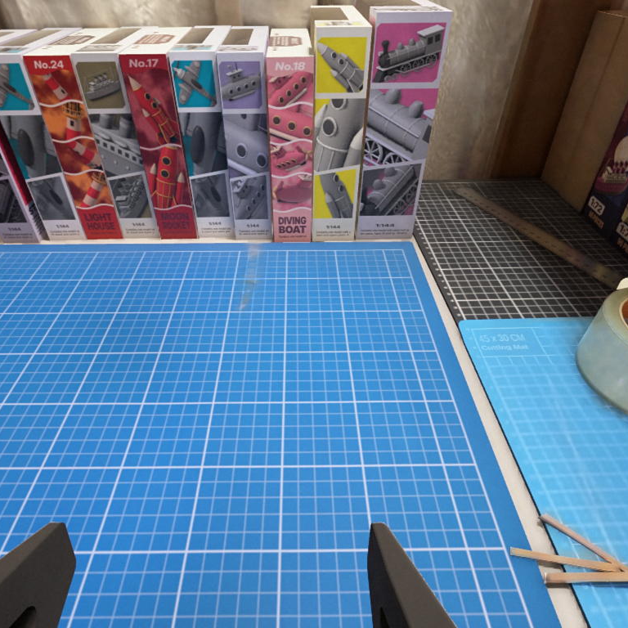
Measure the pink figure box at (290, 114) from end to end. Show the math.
Actual span ≈ 21.4 cm
Edges: (290, 28), (290, 241)
Apparent span = 241 - 28 = 213 px
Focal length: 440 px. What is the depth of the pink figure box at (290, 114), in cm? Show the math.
Distance from the camera = focal length · actual span / apparent span = 440 · 21.4 / 213 = 44.2 cm
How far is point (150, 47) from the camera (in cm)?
39.9
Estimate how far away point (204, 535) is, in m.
0.243
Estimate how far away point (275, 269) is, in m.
0.440
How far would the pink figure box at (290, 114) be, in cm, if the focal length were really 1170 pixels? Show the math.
Distance from the camera = focal length · actual span / apparent span = 1170 · 21.4 / 213 = 117.5 cm
